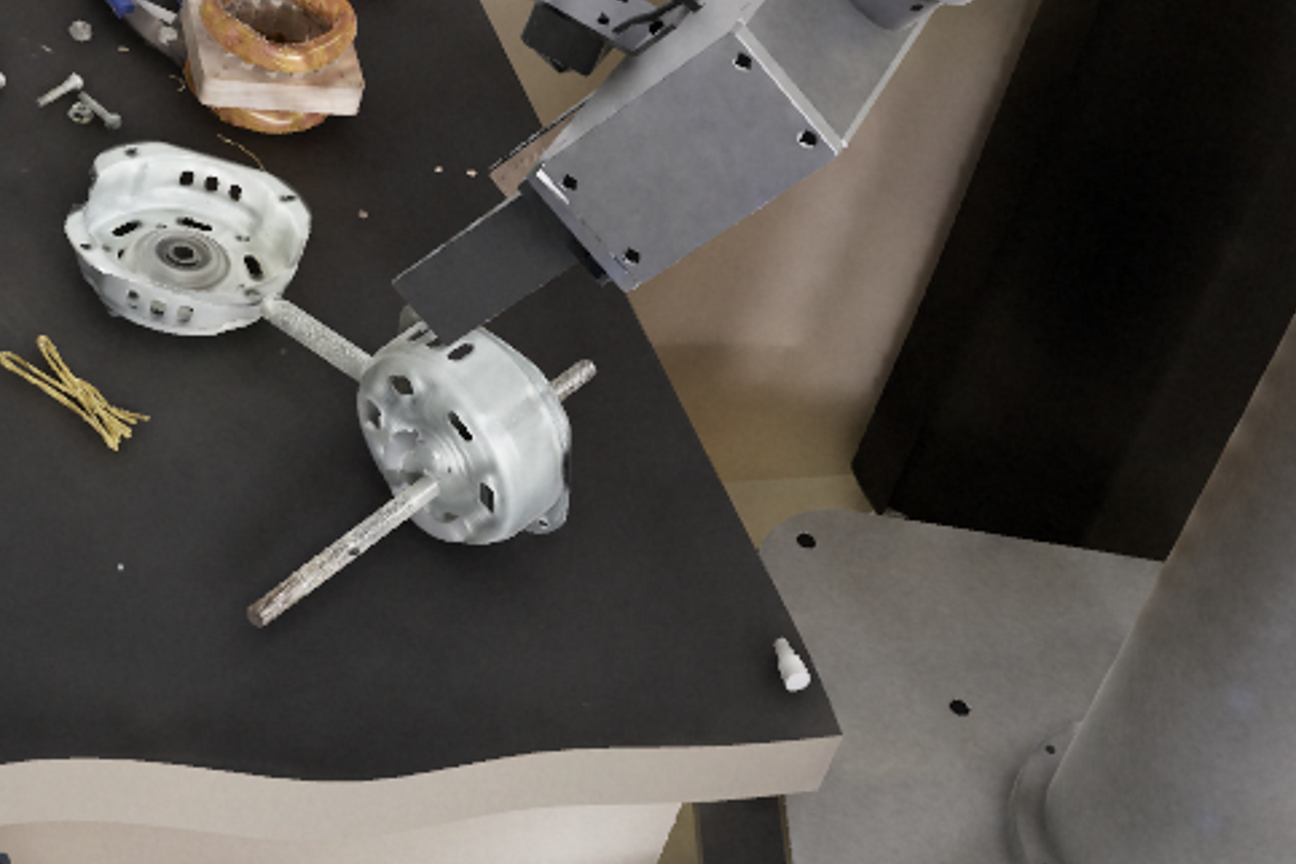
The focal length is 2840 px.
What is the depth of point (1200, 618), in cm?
140.3
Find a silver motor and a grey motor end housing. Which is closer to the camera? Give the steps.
Silver motor: at (473, 481), depth ≈ 96.5 cm
Grey motor end housing: at (151, 250), depth ≈ 106.4 cm
Comparison: 96.5 < 106.4
Closer: silver motor
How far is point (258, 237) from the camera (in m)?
1.09
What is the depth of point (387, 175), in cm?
116.5
